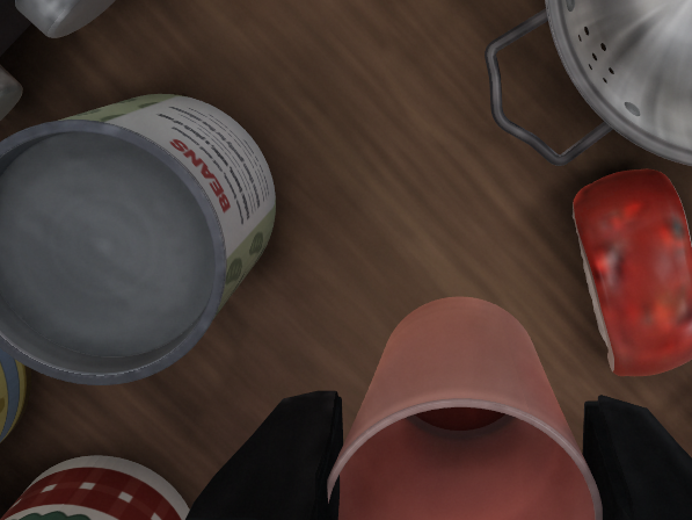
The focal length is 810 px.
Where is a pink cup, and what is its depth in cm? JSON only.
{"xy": [445, 396], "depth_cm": 11.6}
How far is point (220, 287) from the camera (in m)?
0.192
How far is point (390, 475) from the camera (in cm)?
15.3
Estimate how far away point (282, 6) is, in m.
0.233
